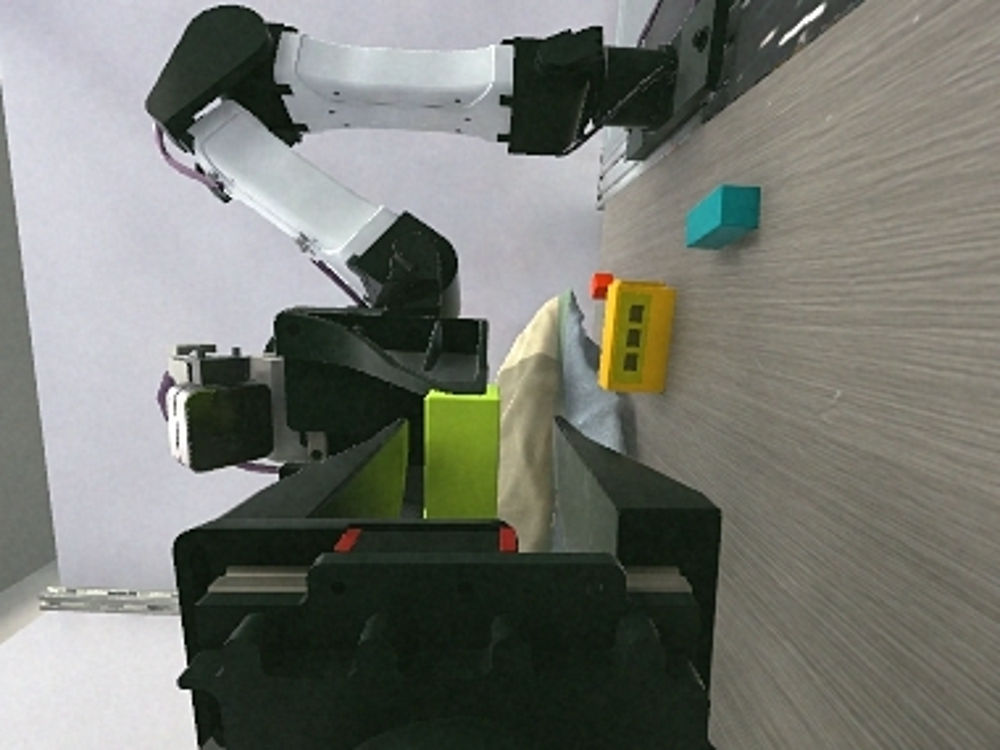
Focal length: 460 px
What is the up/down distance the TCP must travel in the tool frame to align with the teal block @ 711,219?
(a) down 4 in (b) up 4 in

(b) up 4 in

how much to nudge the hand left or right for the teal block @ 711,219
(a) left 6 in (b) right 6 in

(b) right 6 in

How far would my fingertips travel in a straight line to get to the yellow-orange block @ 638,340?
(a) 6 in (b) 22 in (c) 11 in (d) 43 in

(c) 11 in

